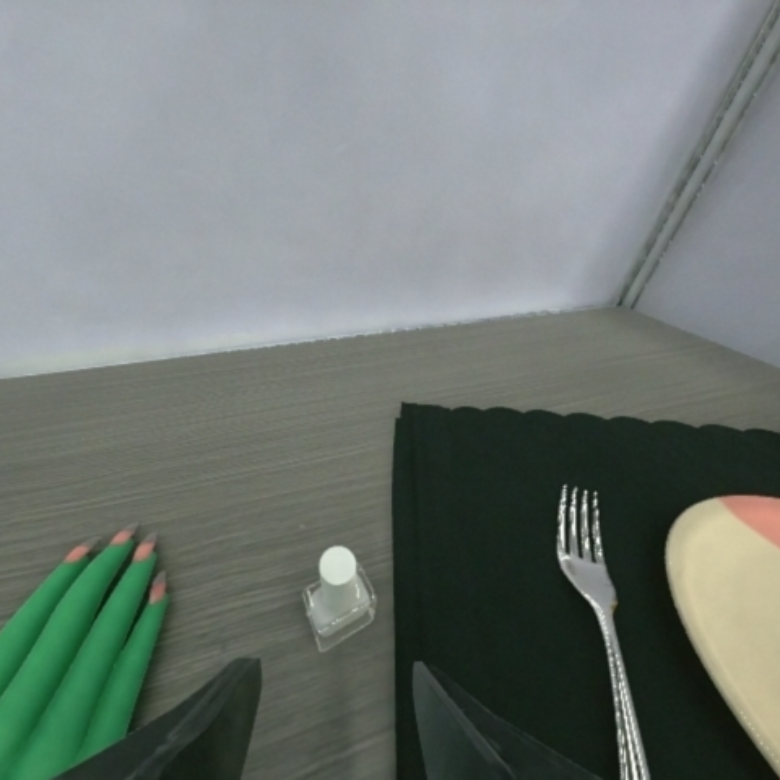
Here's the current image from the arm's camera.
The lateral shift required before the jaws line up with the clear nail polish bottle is 0.4 centimeters to the left.
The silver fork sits 13.3 centimeters from the gripper's fingertips.
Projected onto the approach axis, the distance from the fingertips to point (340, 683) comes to 3.7 centimeters.
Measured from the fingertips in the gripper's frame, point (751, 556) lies 24.4 centimeters to the right, 4.1 centimeters down and 8.2 centimeters forward.
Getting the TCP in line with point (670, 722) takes 14.3 centimeters to the right and 7.3 centimeters down.
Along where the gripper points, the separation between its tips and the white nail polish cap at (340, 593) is 3.3 centimeters.
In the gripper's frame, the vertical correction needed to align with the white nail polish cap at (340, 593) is 1.5 centimeters down.
